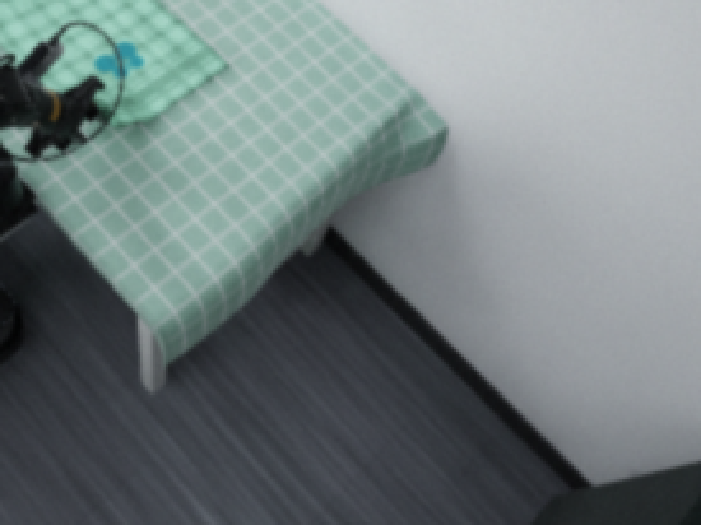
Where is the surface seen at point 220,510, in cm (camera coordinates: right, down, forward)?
(-28.5, 52.8, 181.5)

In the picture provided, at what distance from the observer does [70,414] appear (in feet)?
5.95

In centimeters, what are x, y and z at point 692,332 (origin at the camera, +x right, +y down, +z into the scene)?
(53.0, 10.3, 134.1)

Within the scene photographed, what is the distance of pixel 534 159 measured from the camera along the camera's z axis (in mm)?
1322

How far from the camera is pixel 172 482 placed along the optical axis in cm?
181.2

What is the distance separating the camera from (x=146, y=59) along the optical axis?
1309 mm

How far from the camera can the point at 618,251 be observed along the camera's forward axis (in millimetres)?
1331

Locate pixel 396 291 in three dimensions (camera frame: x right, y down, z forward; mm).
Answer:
(105, 64, 1996)

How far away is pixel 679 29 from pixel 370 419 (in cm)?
121.7

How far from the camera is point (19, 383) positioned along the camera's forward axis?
1809mm

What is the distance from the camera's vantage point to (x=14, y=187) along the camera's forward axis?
1106mm

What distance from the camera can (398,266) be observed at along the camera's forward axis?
1.91m

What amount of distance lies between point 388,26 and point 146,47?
0.41 metres

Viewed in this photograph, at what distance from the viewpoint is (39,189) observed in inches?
47.19
